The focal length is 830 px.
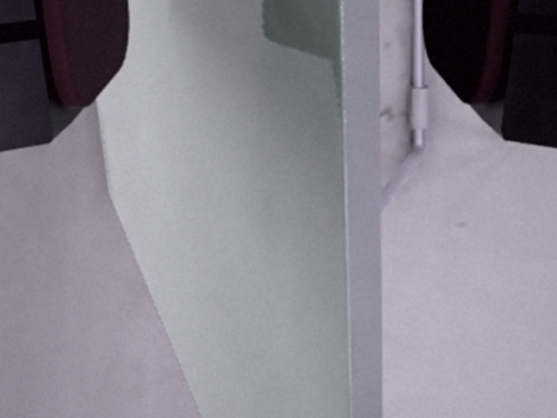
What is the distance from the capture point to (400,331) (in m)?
0.41

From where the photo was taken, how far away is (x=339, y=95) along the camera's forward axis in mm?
88

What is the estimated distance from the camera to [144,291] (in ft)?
1.35

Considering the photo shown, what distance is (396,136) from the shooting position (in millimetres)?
376

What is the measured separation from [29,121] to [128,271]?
303 millimetres

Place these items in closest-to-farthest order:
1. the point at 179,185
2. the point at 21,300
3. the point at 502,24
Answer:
the point at 502,24
the point at 179,185
the point at 21,300

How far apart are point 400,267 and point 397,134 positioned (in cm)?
6.6

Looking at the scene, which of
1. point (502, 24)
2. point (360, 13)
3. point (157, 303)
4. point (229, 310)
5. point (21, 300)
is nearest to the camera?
point (360, 13)

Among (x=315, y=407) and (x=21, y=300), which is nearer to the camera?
(x=315, y=407)

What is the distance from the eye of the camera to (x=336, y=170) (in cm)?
9.3

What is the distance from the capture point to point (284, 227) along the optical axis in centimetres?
11.6

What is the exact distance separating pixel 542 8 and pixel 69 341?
14.31 inches

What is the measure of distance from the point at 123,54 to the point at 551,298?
0.31m

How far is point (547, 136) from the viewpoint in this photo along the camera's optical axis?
112 millimetres

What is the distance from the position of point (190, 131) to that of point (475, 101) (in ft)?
0.23

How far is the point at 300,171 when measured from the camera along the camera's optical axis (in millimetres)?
105

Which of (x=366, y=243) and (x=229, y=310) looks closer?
(x=366, y=243)

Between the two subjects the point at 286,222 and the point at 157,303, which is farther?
the point at 157,303

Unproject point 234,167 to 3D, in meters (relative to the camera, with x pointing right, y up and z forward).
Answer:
(-0.007, 0.007, 0.139)

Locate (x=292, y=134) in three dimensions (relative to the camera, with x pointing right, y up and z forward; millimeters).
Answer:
(2, 10, 106)

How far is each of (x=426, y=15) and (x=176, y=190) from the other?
0.278 feet

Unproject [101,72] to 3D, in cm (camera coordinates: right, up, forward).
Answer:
(-2.7, 2.1, 12.6)

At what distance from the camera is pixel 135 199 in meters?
0.29
